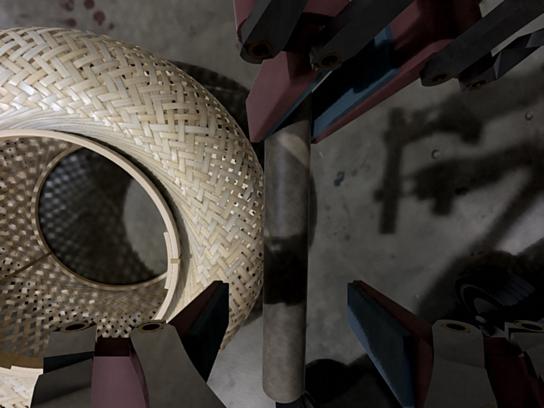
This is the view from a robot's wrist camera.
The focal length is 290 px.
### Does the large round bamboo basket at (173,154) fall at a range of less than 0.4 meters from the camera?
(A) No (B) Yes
(B) Yes

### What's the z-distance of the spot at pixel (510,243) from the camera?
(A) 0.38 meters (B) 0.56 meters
(B) 0.56 meters

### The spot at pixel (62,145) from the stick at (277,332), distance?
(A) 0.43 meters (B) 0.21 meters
(A) 0.43 meters

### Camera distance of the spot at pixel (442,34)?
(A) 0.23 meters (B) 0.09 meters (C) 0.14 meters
(B) 0.09 meters

